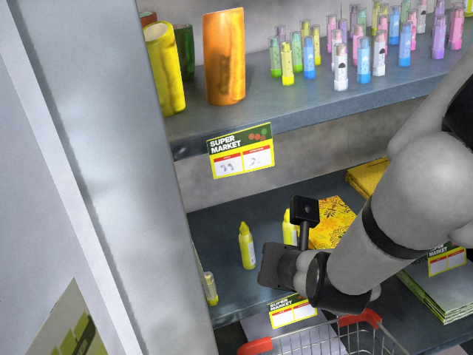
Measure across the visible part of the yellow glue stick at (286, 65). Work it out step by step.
Actual span ~ 7.8 cm
Endpoints: (285, 40), (288, 85)
Apparent span = sqrt((288 - 285)**2 + (85 - 40)**2) = 45 px
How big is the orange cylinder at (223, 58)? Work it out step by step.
Actual span ~ 15.1 cm
Endpoints: (222, 10), (225, 105)
Apparent span = sqrt((225 - 222)**2 + (105 - 10)**2) = 95 px
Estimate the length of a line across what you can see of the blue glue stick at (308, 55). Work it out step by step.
Actual span ~ 7.7 cm
Endpoints: (307, 35), (310, 78)
Apparent span = sqrt((310 - 307)**2 + (78 - 35)**2) = 43 px
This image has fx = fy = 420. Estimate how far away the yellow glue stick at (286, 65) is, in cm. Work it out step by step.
Distance = focal length * actual span / apparent span = 420 * 7.8 / 45 = 72.8 cm
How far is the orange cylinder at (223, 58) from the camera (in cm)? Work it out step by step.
Distance = focal length * actual span / apparent span = 420 * 15.1 / 95 = 66.8 cm
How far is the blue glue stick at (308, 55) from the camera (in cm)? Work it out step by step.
Distance = focal length * actual span / apparent span = 420 * 7.7 / 43 = 75.2 cm
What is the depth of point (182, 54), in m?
0.840
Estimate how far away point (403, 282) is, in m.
1.323
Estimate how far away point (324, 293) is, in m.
0.448
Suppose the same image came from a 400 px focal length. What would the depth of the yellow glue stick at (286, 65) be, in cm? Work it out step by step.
Distance = focal length * actual span / apparent span = 400 * 7.8 / 45 = 69.3 cm
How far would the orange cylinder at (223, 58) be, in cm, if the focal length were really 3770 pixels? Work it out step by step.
Distance = focal length * actual span / apparent span = 3770 * 15.1 / 95 = 599.2 cm
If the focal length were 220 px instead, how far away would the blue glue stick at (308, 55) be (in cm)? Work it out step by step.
Distance = focal length * actual span / apparent span = 220 * 7.7 / 43 = 39.4 cm
